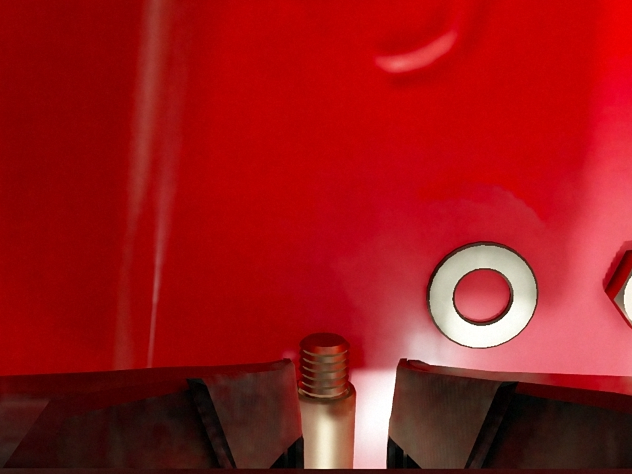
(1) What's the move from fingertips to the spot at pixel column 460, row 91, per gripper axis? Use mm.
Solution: right by 17 mm / up by 41 mm / forward by 17 mm
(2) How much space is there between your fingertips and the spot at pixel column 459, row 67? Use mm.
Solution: 50 mm
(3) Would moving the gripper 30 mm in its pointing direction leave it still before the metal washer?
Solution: no
